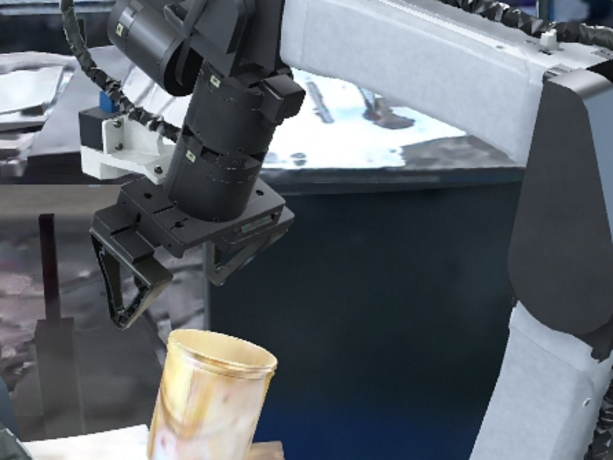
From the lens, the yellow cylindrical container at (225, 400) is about 113 centimetres away.
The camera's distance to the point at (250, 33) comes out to 78 centimetres.
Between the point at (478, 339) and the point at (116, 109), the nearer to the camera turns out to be the point at (116, 109).
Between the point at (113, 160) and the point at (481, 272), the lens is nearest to the point at (113, 160).
